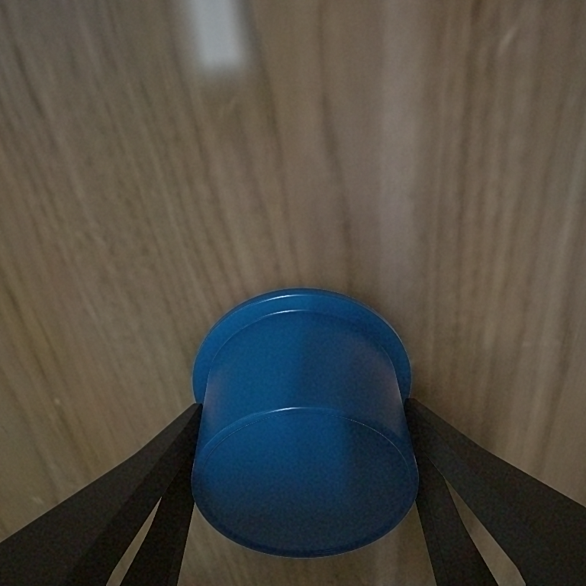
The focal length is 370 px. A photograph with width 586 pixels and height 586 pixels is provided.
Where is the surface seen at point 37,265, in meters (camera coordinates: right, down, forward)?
(-0.085, -0.009, 0.122)

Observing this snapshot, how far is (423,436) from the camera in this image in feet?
0.331

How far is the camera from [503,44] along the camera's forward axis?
0.095 meters

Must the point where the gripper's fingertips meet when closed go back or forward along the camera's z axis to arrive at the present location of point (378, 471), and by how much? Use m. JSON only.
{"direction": "back", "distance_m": 0.024}

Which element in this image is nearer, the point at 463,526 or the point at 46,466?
the point at 463,526

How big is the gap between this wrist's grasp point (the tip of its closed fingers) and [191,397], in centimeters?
5.0

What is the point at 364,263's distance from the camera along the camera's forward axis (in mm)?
121

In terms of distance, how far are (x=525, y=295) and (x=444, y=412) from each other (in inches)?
2.22

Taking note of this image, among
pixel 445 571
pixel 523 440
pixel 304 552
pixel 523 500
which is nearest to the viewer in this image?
pixel 523 500

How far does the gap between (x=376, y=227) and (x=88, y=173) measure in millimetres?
89

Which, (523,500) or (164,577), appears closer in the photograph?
(523,500)

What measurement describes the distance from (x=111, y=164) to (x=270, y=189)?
0.047m

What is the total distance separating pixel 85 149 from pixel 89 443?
0.122 metres

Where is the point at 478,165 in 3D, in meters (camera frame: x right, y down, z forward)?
(0.055, -0.037, 0.108)

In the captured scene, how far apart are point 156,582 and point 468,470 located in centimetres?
8.0

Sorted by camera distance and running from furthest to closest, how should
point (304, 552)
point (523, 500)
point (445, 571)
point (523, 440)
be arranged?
point (523, 440), point (304, 552), point (445, 571), point (523, 500)

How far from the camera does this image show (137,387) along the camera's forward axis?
0.144m

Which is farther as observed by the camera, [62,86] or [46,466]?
[46,466]

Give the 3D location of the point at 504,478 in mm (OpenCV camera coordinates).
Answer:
(42, 37, 72)

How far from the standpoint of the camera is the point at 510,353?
0.137 m

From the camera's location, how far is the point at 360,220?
11.5 cm

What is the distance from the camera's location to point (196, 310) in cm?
12.9

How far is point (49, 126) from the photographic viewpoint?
10.3 cm

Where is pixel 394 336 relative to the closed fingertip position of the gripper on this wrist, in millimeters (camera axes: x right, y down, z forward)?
(32, -26, 5)

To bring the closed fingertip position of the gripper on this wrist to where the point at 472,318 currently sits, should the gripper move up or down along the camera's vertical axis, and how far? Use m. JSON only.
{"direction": "up", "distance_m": 0.032}

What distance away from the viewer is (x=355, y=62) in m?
0.097

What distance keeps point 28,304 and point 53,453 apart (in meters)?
0.075
